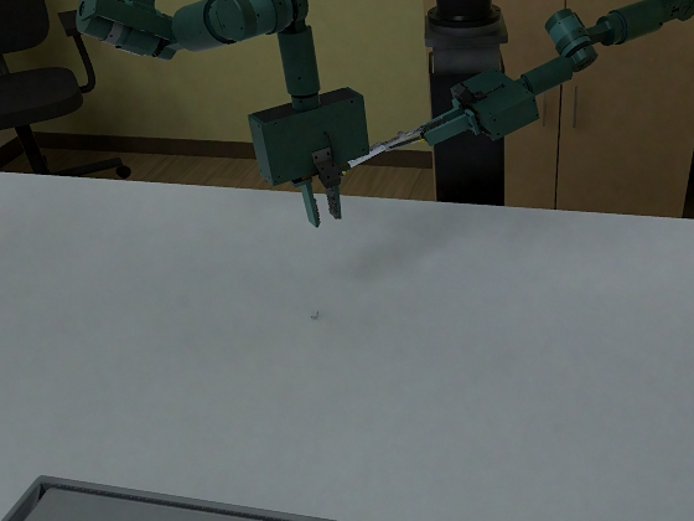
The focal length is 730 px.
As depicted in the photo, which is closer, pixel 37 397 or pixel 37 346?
pixel 37 397

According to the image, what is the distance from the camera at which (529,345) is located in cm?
103.6

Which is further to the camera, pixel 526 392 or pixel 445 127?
pixel 445 127

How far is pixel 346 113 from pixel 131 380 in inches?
19.09

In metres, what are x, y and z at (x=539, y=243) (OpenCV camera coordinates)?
(0.339, -0.030, 1.253)

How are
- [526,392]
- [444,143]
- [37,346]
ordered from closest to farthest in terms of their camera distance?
[526,392] < [37,346] < [444,143]

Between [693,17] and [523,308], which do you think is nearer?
[523,308]

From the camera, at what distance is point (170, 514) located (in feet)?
2.890

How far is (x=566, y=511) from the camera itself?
79.3 centimetres

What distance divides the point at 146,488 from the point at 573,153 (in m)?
1.938

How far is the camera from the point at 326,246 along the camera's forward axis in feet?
4.357

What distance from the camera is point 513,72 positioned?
7.721 feet

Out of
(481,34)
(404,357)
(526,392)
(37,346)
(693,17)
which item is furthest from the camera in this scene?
(693,17)

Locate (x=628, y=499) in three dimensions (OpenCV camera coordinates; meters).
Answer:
(0.324, 0.275, 0.793)

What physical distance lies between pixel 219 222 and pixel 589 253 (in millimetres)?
694

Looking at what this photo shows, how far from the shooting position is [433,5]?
2.322 m

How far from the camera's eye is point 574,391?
37.28 inches

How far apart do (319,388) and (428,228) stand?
43.7cm

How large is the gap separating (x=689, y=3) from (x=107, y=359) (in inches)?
46.10

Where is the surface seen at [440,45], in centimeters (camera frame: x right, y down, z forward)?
(16.8, -38.1, 130.2)

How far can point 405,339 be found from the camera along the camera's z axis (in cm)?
108.5

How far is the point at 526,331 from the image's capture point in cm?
106.2

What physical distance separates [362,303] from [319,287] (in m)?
0.090
